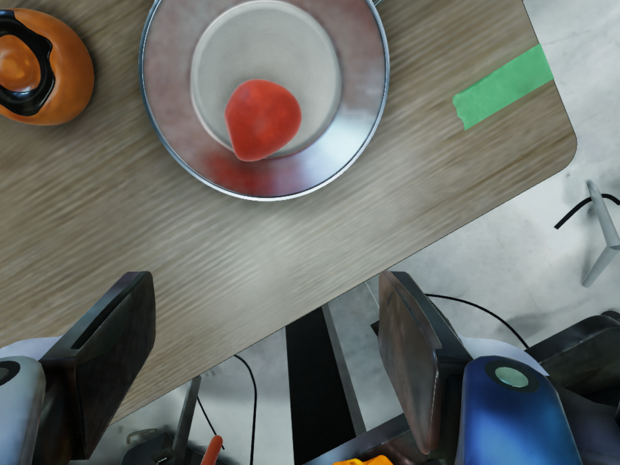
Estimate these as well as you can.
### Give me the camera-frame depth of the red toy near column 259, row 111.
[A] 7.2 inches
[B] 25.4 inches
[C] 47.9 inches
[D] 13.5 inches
A

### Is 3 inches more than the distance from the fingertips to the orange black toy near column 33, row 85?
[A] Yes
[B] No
B

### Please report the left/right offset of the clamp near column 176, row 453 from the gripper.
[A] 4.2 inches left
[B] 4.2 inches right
A

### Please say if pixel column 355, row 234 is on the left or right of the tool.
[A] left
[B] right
B

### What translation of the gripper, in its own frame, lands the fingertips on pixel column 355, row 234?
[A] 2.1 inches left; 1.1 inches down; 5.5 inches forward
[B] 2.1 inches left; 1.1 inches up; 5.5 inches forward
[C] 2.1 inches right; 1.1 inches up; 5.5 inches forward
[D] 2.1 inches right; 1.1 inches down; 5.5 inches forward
D

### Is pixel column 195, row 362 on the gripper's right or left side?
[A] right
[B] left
B

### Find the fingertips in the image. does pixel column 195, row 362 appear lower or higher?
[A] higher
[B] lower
B

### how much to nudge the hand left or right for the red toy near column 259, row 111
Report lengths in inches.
0.3 inches left

